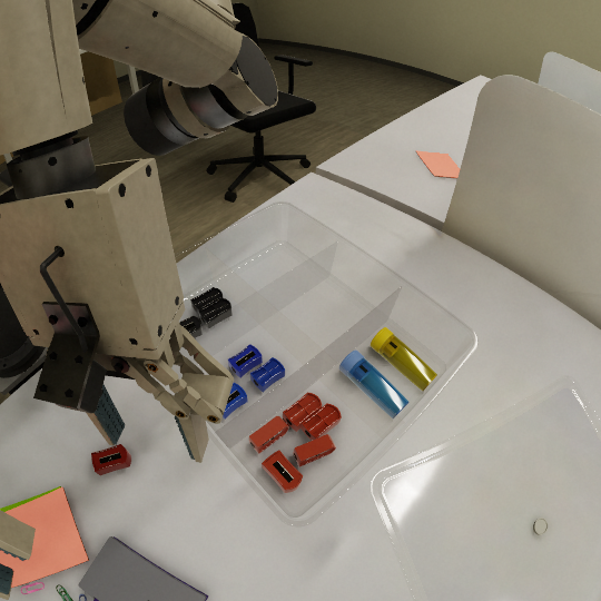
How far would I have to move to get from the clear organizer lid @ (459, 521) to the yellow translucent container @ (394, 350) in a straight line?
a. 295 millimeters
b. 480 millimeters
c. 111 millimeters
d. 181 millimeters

d.

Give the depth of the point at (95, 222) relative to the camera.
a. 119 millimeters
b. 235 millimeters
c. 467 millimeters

a.

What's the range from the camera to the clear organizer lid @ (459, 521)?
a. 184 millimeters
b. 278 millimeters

b.

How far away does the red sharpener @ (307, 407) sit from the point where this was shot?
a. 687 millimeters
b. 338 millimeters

b.

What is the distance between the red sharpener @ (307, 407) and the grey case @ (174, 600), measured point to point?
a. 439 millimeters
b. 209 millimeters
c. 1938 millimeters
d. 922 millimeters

b.

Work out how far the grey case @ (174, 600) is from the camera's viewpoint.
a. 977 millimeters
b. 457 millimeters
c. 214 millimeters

c.

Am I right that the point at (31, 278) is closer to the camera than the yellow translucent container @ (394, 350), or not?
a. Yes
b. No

a.

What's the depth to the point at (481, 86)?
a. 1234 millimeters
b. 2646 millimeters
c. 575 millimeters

a.

